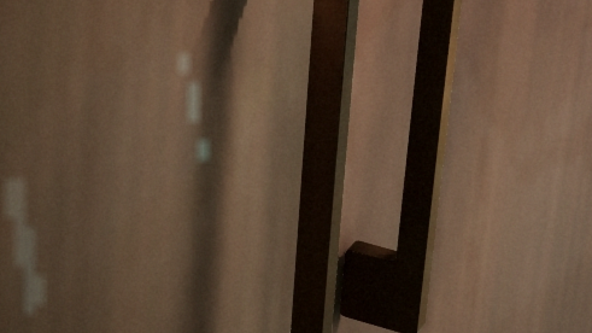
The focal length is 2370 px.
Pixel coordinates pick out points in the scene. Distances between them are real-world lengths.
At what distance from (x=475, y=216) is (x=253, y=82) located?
1.058ft

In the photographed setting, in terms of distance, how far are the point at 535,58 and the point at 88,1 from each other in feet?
1.63

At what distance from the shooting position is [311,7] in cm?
82.3

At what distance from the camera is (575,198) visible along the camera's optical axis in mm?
1272

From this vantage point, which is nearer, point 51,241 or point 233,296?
point 51,241

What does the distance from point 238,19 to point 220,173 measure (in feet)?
0.17

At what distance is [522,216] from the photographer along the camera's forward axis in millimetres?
1175

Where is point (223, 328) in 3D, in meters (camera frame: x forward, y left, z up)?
(0.822, 0.025, -0.056)

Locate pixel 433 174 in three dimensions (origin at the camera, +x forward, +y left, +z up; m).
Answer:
(0.892, -0.052, -0.003)

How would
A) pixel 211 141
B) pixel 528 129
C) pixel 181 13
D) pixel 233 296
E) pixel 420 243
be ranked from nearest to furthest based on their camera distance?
pixel 181 13
pixel 211 141
pixel 233 296
pixel 420 243
pixel 528 129

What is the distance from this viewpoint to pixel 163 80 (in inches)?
28.31

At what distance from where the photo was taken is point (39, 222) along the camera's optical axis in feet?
2.18

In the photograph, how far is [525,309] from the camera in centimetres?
122.8

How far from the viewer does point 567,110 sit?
47.47 inches

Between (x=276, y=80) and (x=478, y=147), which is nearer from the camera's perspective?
(x=276, y=80)

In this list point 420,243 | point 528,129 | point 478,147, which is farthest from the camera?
point 528,129

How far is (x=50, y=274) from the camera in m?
0.68

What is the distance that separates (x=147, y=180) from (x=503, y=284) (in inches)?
18.59

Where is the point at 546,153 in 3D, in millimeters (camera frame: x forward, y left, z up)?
(1189, -126, 6)

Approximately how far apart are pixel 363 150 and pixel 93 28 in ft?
0.88

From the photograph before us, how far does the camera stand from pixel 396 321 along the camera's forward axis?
0.92 m

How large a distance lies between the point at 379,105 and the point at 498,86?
0.540 ft

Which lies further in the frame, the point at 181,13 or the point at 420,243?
the point at 420,243
